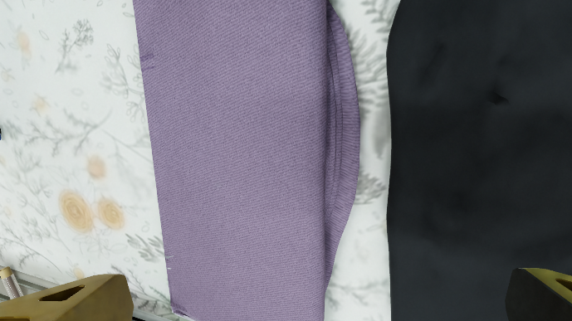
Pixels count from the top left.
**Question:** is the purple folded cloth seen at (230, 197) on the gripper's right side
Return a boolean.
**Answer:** false

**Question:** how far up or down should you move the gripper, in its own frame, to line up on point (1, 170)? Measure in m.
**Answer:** 0.095 m down

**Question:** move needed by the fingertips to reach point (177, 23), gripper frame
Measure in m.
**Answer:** 0.079 m left, then 0.043 m up, then 0.146 m forward

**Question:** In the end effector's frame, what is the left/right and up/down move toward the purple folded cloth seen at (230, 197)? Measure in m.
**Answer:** 0.053 m left, then 0.055 m down

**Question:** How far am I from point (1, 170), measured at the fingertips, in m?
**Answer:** 0.373 m

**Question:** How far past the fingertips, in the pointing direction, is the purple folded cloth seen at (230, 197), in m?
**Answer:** 0.120 m

